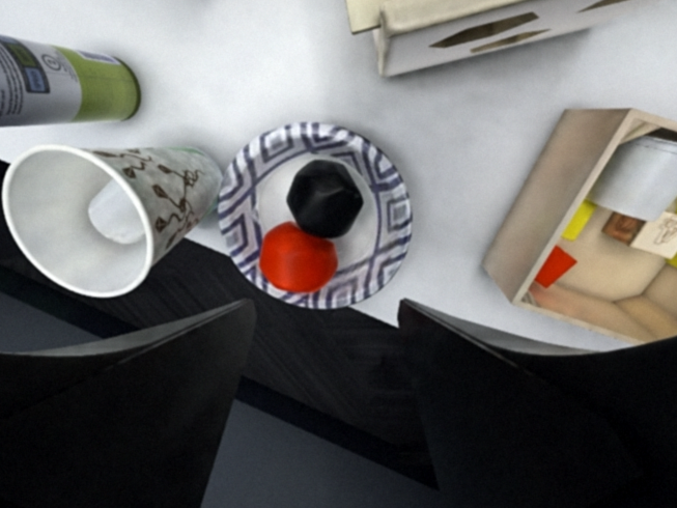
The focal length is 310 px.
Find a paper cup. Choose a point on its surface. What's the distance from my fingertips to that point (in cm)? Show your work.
Where the fingertips would meet: pixel (326, 308), depth ≈ 12.2 cm
Paper cup: pixel (53, 173), depth ≈ 18.7 cm
Ahead = object depth - fingertip depth = 18.7 - 12.2 = 6.5 cm
Right of the fingertips ≈ -16.6 cm
Down from the fingertips ≈ -6.1 cm
Distance = sqrt(ahead^2 + right^2 + down^2) = sqrt(6.5^2 + (-16.6)^2 + (-6.1)^2) = 18.8 cm
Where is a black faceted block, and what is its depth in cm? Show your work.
Position in the image: (329, 205)
Edges: (305, 164), (343, 235)
Size in pixels = sqrt((343 - 305)^2 + (235 - 164)^2) = 81 px
Physical size ≈ 5.9 cm
Distance from the camera = focal length * physical size / size in pixels = 310 * 5.9 / 81 = 22.6 cm
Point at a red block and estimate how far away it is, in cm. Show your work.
Position in the image: (293, 273)
Edges: (262, 243), (330, 279)
Size in pixels = sqrt((330 - 262)^2 + (279 - 243)^2) = 77 px
Physical size ≈ 5.8 cm
Distance from the camera = focal length * physical size / size in pixels = 310 * 5.8 / 77 = 23.4 cm
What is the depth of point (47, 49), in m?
0.191
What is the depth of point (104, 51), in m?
0.250
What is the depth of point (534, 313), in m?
0.278
